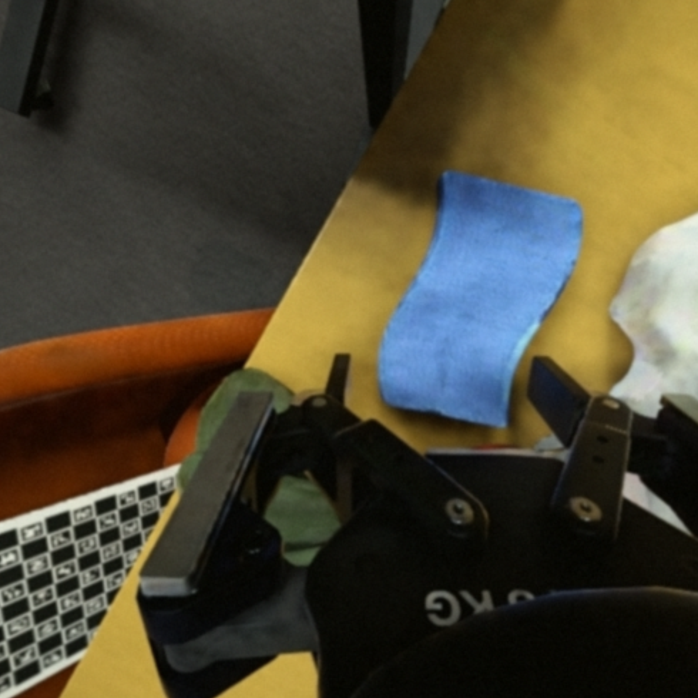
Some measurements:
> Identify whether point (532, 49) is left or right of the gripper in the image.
right
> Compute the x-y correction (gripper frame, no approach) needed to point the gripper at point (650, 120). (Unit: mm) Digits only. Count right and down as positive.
[100, -110]
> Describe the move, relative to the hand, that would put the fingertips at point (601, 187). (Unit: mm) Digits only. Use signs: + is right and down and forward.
[80, -80, 25]
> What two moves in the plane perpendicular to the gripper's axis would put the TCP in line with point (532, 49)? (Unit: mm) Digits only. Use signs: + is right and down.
[43, -140]
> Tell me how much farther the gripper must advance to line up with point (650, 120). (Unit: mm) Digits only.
31
